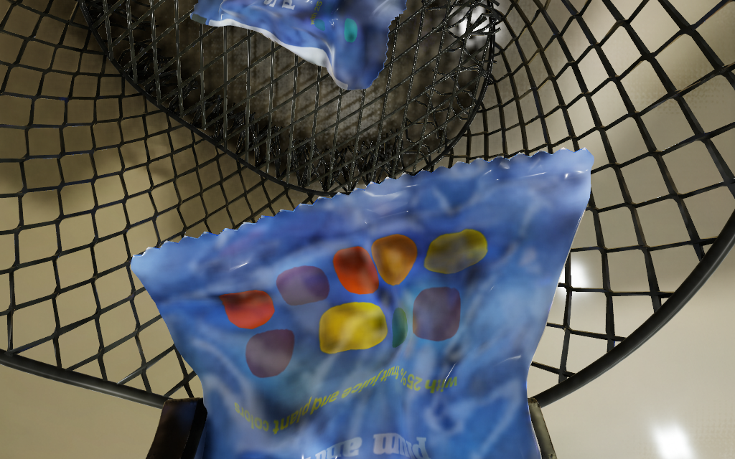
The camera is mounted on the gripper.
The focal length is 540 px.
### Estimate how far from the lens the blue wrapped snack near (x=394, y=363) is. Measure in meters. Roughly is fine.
about 0.08 m

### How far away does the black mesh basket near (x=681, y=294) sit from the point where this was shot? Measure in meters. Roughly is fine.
about 0.11 m

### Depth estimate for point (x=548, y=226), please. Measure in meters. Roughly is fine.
about 0.08 m

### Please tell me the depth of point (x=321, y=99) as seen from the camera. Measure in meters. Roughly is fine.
about 0.21 m

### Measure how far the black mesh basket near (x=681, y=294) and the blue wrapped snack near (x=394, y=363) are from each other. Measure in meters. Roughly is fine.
about 0.07 m

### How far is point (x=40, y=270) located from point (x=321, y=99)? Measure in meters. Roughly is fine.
about 0.15 m

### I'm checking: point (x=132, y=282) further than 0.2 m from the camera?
no

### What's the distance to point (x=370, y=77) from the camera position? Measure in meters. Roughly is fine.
about 0.15 m

